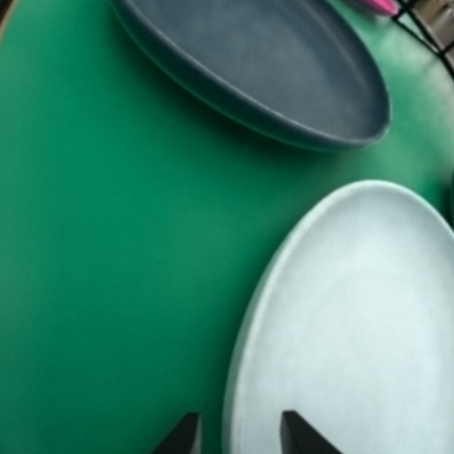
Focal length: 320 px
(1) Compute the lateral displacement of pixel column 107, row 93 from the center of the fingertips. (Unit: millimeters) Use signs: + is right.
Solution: -54
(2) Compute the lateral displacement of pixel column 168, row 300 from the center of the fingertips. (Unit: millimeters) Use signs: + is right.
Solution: -24
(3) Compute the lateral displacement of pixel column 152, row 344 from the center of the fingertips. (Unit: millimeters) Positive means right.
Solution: -28
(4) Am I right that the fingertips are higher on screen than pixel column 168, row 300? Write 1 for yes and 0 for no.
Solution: 0
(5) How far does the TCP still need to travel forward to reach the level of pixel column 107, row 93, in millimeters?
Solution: 56
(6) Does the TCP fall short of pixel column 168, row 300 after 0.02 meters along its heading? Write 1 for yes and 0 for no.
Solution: 1
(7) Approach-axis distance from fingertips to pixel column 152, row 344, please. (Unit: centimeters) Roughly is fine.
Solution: 2
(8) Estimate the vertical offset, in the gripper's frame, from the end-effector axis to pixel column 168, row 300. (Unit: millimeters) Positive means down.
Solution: -27
